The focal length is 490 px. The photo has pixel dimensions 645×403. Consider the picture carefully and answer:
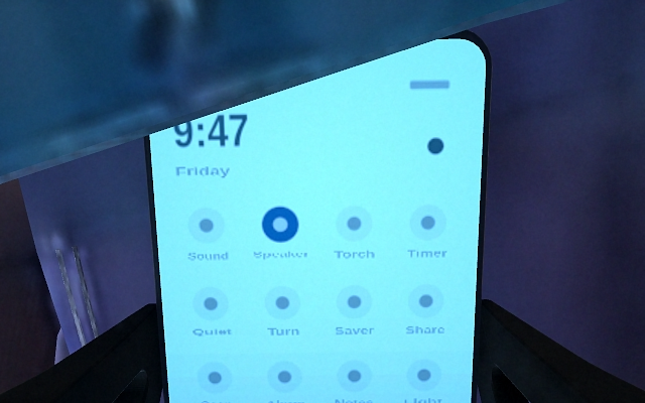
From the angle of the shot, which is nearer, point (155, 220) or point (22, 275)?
point (155, 220)

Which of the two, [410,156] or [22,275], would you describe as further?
[22,275]

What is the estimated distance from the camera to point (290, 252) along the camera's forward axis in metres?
0.105

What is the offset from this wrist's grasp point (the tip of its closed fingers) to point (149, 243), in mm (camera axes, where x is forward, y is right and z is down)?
(15, -45, -17)

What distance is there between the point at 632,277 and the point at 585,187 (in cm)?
2.8

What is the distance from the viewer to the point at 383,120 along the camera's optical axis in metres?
0.100

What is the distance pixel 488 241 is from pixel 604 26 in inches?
2.33

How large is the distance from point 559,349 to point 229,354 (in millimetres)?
67

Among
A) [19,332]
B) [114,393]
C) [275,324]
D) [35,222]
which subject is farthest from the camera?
[19,332]

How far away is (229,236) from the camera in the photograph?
10.5 cm

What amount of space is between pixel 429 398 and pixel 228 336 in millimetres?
47

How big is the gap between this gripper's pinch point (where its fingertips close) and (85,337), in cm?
6.6

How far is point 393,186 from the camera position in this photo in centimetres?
10.3

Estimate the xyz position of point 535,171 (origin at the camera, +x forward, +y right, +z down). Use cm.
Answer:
(12.5, 5.4, -0.8)

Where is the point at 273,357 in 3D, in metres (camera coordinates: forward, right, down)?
(0.110, -0.011, 0.035)

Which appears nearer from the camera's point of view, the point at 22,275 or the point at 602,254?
the point at 602,254

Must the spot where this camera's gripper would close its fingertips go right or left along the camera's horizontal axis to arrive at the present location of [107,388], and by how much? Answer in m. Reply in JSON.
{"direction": "left", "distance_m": 0.036}

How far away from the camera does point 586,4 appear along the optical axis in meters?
0.119

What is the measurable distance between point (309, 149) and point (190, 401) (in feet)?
0.206

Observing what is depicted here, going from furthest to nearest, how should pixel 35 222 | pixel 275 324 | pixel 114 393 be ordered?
pixel 35 222
pixel 275 324
pixel 114 393

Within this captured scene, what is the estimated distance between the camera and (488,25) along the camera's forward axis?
12.0cm

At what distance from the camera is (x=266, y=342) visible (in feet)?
0.357

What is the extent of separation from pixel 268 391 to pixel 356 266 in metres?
0.035

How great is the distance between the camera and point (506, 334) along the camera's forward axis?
0.094 metres

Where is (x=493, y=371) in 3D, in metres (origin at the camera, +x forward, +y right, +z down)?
(0.102, 0.035, 0.035)

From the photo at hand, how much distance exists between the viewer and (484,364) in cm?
10.7

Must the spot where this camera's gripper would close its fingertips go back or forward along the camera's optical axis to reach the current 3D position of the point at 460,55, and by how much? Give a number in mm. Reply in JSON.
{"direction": "back", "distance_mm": 17}
